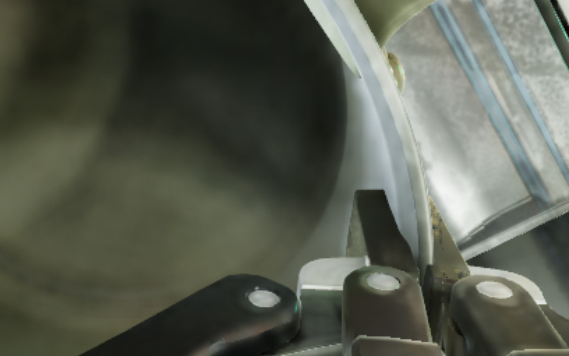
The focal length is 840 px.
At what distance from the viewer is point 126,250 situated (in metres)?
0.267

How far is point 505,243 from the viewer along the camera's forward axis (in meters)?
0.389

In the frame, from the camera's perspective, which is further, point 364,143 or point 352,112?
point 352,112

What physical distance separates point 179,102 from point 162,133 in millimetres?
11

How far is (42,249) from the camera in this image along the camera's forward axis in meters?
0.268

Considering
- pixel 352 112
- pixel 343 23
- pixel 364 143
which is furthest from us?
pixel 352 112

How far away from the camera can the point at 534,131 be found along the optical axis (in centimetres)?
31.9

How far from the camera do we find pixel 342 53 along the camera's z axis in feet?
0.471

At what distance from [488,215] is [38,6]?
0.628 ft

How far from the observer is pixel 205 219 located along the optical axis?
262mm

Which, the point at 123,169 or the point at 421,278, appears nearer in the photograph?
the point at 421,278

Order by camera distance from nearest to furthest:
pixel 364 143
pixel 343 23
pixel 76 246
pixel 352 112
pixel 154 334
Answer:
pixel 154 334, pixel 343 23, pixel 364 143, pixel 352 112, pixel 76 246

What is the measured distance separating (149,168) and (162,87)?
0.026 metres

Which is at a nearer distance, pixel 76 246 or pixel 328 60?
pixel 328 60

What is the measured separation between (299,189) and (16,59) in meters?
0.092

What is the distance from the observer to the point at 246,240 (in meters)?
0.263

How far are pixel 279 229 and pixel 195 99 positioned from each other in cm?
4.7

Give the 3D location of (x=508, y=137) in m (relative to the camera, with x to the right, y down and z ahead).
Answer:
(0.085, -0.015, 0.324)

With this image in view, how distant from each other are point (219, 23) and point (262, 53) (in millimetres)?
15

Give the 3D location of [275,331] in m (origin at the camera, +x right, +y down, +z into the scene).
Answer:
(-0.001, 0.021, 0.113)

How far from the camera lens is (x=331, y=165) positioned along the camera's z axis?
0.803 ft

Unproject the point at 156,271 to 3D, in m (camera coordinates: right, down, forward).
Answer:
(-0.041, 0.030, 0.269)

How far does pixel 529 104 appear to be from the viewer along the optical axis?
12.40 inches
